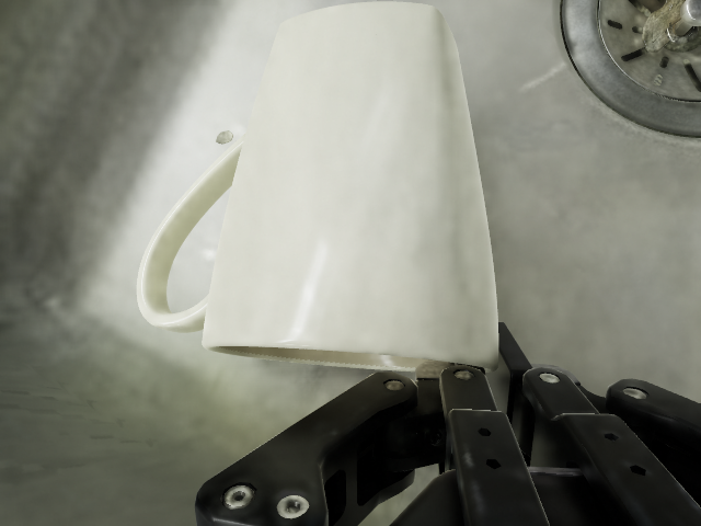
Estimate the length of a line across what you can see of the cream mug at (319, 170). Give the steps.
True size ~ 13.0 cm
Edge pixels: (317, 364), (321, 8)
Apparent size = sqrt((321 - 317)**2 + (364 - 8)**2) = 356 px
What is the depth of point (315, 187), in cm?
12.1
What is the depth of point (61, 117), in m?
0.232
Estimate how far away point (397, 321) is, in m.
0.109
